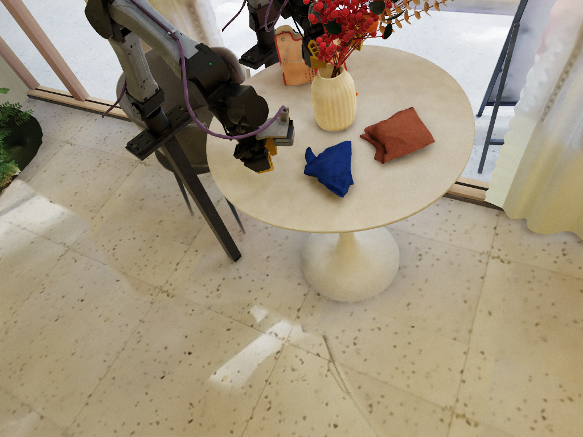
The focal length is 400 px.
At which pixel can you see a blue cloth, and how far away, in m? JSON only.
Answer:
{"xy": [333, 165], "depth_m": 0.906}

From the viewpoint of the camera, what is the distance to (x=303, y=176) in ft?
3.176

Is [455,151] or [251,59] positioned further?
[251,59]

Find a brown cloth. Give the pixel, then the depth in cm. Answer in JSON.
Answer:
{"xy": [408, 135], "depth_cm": 93.4}

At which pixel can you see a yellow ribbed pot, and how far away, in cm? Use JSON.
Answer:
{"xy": [340, 112], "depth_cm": 97.6}

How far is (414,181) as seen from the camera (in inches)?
35.40

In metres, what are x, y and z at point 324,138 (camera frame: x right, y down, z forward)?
(0.086, -0.207, 1.030)

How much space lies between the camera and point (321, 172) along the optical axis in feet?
2.929

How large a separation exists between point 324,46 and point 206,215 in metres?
0.816

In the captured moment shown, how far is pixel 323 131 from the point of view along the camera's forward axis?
3.433 feet

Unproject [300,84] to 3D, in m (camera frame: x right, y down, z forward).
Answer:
(0.026, -0.396, 1.177)

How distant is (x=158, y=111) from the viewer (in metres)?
1.091

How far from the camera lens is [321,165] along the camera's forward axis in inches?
35.62

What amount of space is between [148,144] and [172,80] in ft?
1.853

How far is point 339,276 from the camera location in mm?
1569

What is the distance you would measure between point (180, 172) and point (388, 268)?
34.02 inches

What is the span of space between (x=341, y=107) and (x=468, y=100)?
33.6cm

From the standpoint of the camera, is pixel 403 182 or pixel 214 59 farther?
pixel 403 182

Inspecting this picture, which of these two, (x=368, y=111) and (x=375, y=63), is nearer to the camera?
(x=368, y=111)

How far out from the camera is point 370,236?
165.6 centimetres
